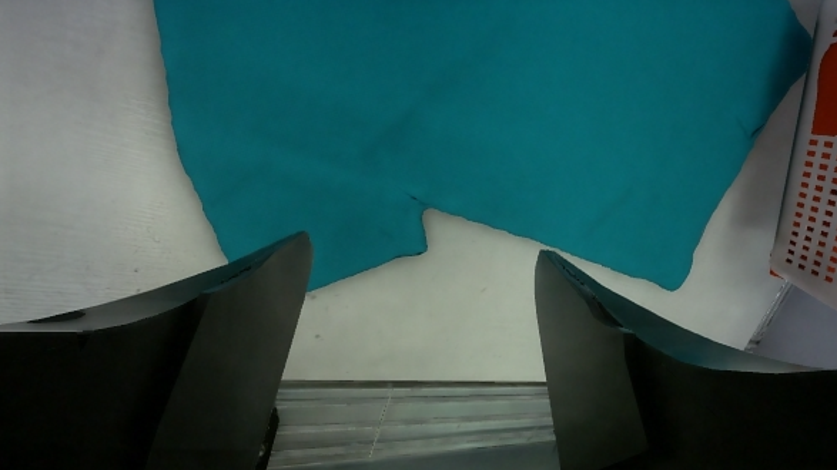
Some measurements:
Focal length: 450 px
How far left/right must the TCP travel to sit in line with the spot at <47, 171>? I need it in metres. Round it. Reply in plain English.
Relative to the jaws, the side-to-side position of the spot at <47, 171> is 0.23m to the left.
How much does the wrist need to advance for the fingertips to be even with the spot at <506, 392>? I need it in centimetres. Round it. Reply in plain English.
Along the gripper's pointing direction, the spot at <506, 392> lies ahead of the fingertips by 7cm.
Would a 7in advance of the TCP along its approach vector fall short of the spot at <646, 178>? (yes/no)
yes
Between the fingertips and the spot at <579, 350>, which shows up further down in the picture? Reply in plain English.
The spot at <579, 350> is further down in the picture.
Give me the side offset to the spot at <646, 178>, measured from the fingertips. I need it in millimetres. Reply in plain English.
Measured left/right from the fingertips, the spot at <646, 178> sits 202mm to the right.
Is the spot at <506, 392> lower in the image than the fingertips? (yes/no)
Yes.
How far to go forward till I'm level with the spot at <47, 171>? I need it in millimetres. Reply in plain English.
Moving straight along its axis, the tool tip reaches the level of the spot at <47, 171> after 99mm.
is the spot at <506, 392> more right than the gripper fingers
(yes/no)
yes
